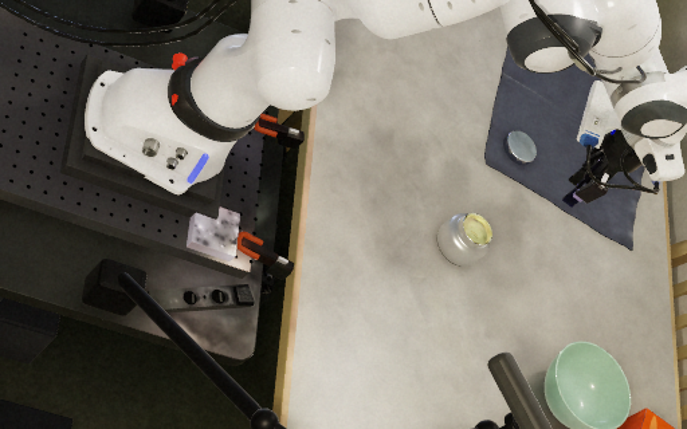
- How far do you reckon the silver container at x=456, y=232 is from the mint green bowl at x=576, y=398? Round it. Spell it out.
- Thirty-four centimetres.
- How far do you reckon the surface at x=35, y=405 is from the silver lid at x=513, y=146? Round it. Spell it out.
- One hundred one centimetres.
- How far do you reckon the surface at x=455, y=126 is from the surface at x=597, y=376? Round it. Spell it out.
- Forty-nine centimetres.
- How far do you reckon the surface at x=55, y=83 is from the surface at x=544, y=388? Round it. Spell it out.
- Ninety-one centimetres.
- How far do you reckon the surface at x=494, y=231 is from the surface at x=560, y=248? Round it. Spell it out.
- Fourteen centimetres.
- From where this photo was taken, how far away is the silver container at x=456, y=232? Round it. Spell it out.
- Two hundred thirty-eight centimetres.
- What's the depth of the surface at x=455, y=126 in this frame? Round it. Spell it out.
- Two hundred fifty-six centimetres.
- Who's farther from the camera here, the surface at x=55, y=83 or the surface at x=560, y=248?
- The surface at x=560, y=248.
